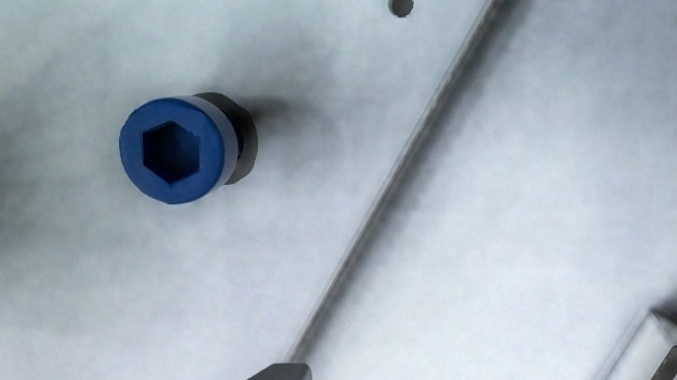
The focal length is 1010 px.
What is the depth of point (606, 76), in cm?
14.6
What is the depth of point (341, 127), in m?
0.140
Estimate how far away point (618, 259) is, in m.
0.153
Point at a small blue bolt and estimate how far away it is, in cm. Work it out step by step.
Location: (199, 144)
Opposite edges: (127, 118), (227, 178)
Apparent size = √((227 - 127)² + (178 - 118)²) = 117 px
True size ≈ 1.4 cm
Distance from the camera = focal length · true size / apparent size = 1010 · 1.4 / 117 = 12.1 cm
